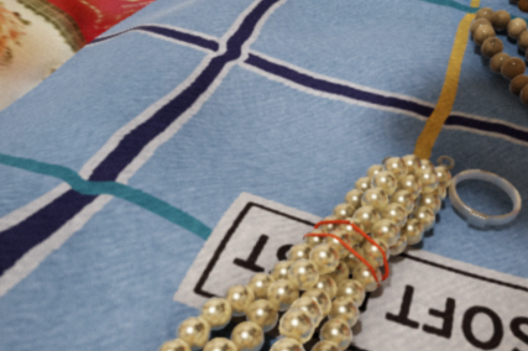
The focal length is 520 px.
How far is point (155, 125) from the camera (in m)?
0.155
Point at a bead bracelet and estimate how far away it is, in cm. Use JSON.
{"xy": [513, 71], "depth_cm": 19.1}
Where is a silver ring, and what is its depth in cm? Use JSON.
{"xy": [479, 220], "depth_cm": 14.7}
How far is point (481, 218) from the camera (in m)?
0.146
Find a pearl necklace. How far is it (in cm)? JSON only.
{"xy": [327, 258], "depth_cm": 11.7}
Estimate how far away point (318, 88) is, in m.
0.187
